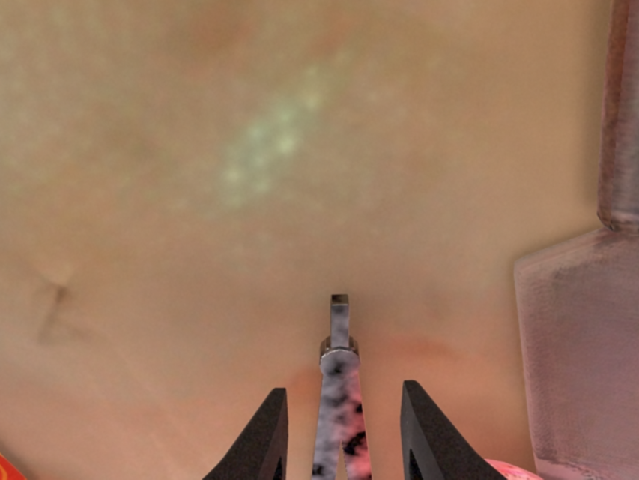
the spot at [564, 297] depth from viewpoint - 134 millimeters
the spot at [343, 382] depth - 151 millimeters
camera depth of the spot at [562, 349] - 142 millimeters
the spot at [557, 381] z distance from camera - 148 millimeters
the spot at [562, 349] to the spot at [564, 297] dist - 17 millimeters
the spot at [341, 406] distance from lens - 156 millimeters
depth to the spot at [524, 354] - 147 millimeters
